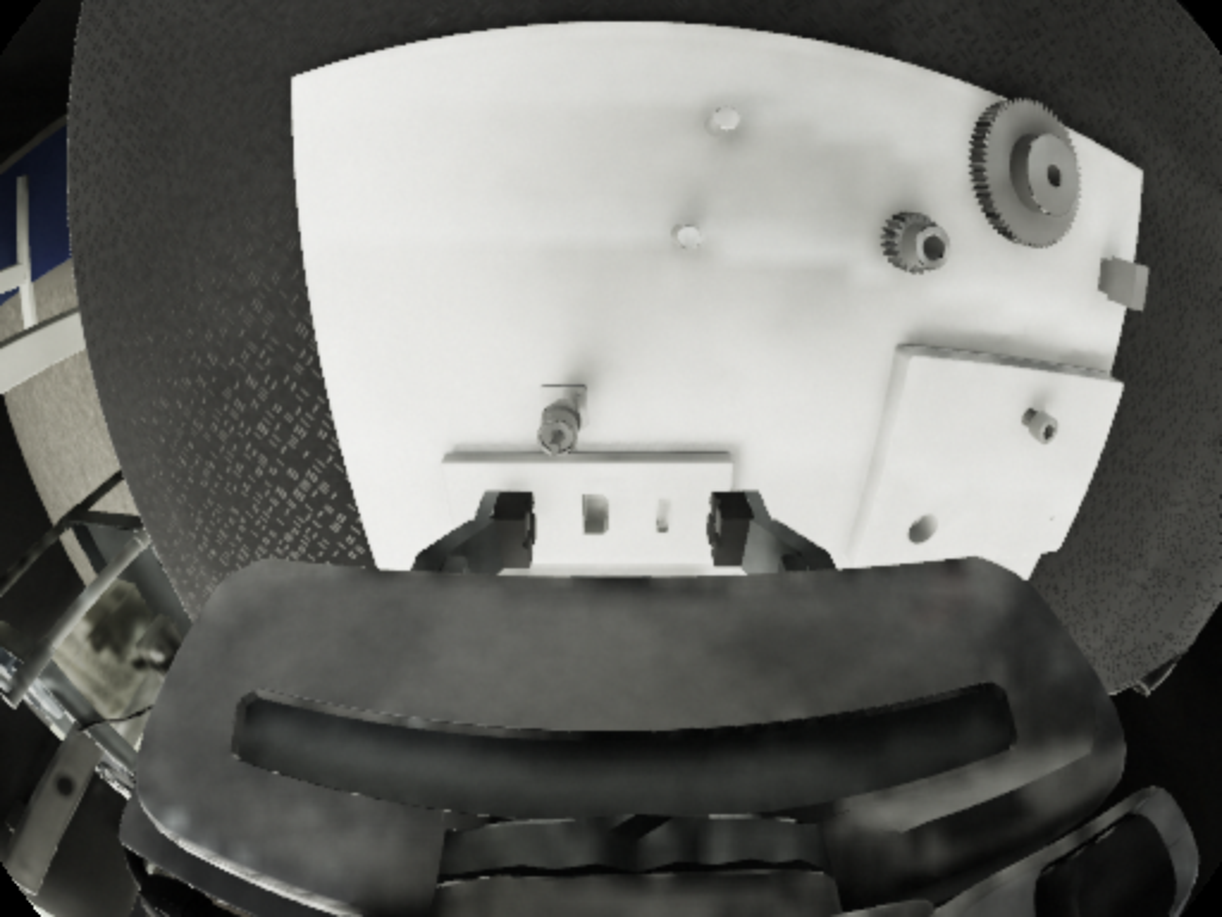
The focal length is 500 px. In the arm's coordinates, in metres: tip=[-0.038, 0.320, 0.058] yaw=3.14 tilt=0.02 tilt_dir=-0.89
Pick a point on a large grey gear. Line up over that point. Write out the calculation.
Large grey gear: at (1041, 173)
Going straight down, the gripper lands at: (621, 439)
Offset right in the image ≈ 0.157 m
Offset up in the image ≈ 0.124 m
Image right, in the arm's axes = (cos(yaw), sin(yaw)) = (cos(3.14), sin(3.14)) = (-1.000, 0.002)
Image up, in the arm's axes = (-sin(yaw), cos(yaw)) = (-0.002, -1.000)
Move = offset right × image right + offset up × image up = 0.157 × (-1.000, 0.002) + 0.124 × (-0.002, -1.000) = (-0.157, -0.124) m
New position = tip + move = (-0.038, 0.320) + (-0.157, -0.124) = (-0.195, 0.196) m
Distance to move = √((-0.157)² + (-0.124)²) = 0.200 m
Lined up before moving (within 0.02 m)? 0.200 ≥ 0.02, so no
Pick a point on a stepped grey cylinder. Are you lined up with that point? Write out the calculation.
Stepped grey cylinder: at (564, 431)
Going straight down, the gripper lands at: (621, 439)
Offset right in the image ≈ -0.019 m
Offset up in the image ≈ 0.015 m
Image right, in the arm's axes = (cos(yaw), sin(yaw)) = (cos(3.14), sin(3.14)) = (-1.000, 0.002)
Image up, in the arm's axes = (-sin(yaw), cos(yaw)) = (-0.002, -1.000)
Move = offset right × image right + offset up × image up = -0.019 × (-1.000, 0.002) + 0.015 × (-0.002, -1.000) = (0.019, -0.015) m
New position = tip + move = (-0.038, 0.320) + (0.019, -0.015) = (-0.019, 0.305) m
Distance to move = √(0.019² + (-0.015)²) = 0.024 m
Lined up (within 0.02 m)? 0.024 ≥ 0.02, so no
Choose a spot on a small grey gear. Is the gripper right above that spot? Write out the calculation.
Small grey gear: at (920, 251)
Going straight down, the gripper lands at: (621, 439)
Offset right in the image ≈ 0.100 m
Offset up in the image ≈ 0.082 m
Image right, in the arm's axes = (cos(yaw), sin(yaw)) = (cos(3.14), sin(3.14)) = (-1.000, 0.002)
Image up, in the arm's axes = (-sin(yaw), cos(yaw)) = (-0.002, -1.000)
Move = offset right × image right + offset up × image up = 0.100 × (-1.000, 0.002) + 0.082 × (-0.002, -1.000) = (-0.100, -0.082) m
New position = tip + move = (-0.038, 0.320) + (-0.100, -0.082) = (-0.138, 0.238) m
Distance to move = √((-0.100)² + (-0.082)²) = 0.129 m
Lined up (within 0.02 m)? 0.129 ≥ 0.02, so no
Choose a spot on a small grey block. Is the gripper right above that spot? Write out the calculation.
Small grey block: at (1132, 290)
Going straight down, the gripper lands at: (621, 439)
Offset right in the image ≈ 0.228 m
Offset up in the image ≈ 0.090 m
Image right, in the arm's axes = (cos(yaw), sin(yaw)) = (cos(3.14), sin(3.14)) = (-1.000, 0.002)
Image up, in the arm's axes = (-sin(yaw), cos(yaw)) = (-0.002, -1.000)
Move = offset right × image right + offset up × image up = 0.228 × (-1.000, 0.002) + 0.090 × (-0.002, -1.000) = (-0.228, -0.090) m
New position = tip + move = (-0.038, 0.320) + (-0.228, -0.090) = (-0.266, 0.230) m
Distance to move = √((-0.228)² + (-0.090)²) = 0.245 m
Lined up (within 0.02 m)? 0.245 ≥ 0.02, so no
